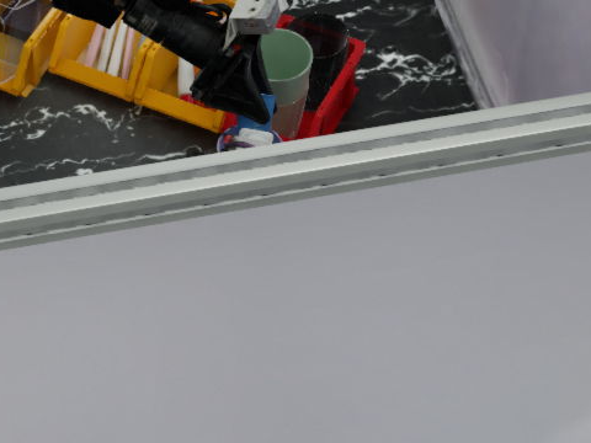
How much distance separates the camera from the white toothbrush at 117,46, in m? 2.79 meters.
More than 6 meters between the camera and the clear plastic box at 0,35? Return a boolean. False
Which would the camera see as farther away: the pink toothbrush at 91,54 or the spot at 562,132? The pink toothbrush at 91,54.
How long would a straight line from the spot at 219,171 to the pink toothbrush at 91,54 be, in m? 1.37 meters.
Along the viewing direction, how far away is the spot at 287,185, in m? 1.46 meters.
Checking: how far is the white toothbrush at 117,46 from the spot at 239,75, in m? 0.41 meters.
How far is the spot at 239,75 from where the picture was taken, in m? 2.42 meters.
